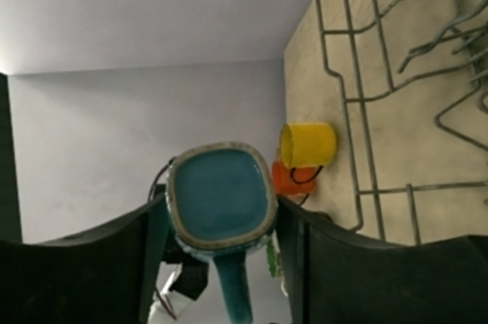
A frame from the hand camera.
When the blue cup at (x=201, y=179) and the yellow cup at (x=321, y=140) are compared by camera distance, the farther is the yellow cup.
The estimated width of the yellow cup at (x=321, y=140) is 113 millimetres.
